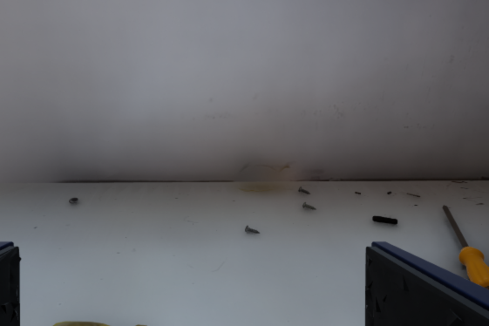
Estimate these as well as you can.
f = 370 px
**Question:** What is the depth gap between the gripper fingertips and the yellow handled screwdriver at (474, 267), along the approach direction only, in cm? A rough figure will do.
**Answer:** 20 cm or so.

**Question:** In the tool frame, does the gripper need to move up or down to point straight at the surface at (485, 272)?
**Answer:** In the gripper's own frame, the vertical direction toward the surface at (485, 272) is down.

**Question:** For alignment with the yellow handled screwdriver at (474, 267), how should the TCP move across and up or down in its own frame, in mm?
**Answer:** It's 217 mm to the right and 56 mm down in the gripper's frame.

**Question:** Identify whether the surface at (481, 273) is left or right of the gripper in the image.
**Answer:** Going by the photo, right.

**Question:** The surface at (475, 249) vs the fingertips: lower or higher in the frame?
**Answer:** In the frame, the surface at (475, 249) appears higher than the fingertips.

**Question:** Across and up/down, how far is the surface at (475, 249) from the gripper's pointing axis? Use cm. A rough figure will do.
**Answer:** The in-plane displacement from the gripper axis to the surface at (475, 249) amounts to 23 cm to the right and 5 cm down.

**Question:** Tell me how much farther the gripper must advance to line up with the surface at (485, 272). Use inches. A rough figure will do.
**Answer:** 8 in in the pointing direction.

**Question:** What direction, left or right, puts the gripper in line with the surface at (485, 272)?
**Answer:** Right for the surface at (485, 272).

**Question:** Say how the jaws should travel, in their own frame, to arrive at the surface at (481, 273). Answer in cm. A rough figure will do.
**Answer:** In the gripper frame, the offset from the fingertips to the surface at (481, 273) is 22 cm to the right, 6 cm down and 19 cm forward.

